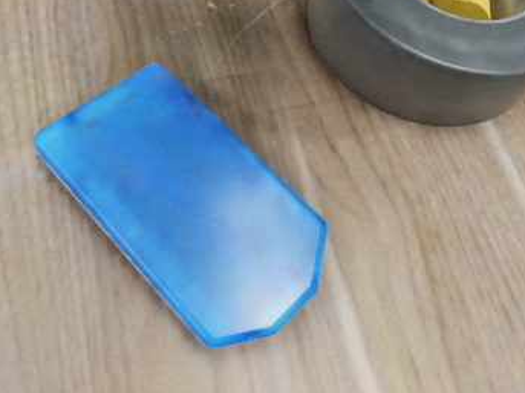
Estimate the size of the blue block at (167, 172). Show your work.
Actual size ≈ 13.2 cm
Opposite edges: (99, 94), (292, 316)
Apparent size = sqrt((292 - 99)^2 + (316 - 94)^2) = 294 px
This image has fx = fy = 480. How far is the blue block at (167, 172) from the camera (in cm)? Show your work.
Distance from the camera = focal length * actual size / apparent size = 480 * 13.2 / 294 = 21.6 cm
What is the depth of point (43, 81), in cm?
25.1
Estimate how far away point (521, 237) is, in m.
0.23
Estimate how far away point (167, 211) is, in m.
0.20
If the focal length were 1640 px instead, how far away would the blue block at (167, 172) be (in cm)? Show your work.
Distance from the camera = focal length * actual size / apparent size = 1640 * 13.2 / 294 = 73.6 cm
